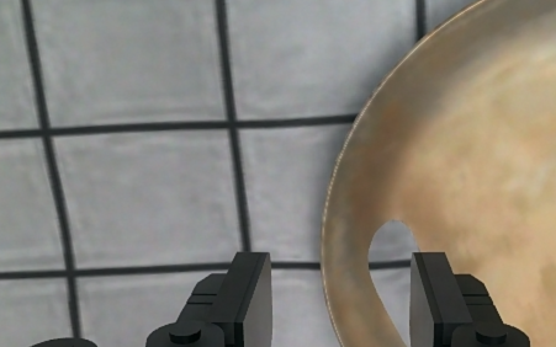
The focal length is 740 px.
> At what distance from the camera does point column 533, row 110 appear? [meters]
0.175
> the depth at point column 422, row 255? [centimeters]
15.1
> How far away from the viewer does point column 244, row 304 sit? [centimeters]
13.1
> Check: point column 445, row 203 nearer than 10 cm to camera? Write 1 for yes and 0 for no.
0
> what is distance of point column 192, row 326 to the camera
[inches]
4.6
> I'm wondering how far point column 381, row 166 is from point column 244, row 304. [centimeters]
6.3
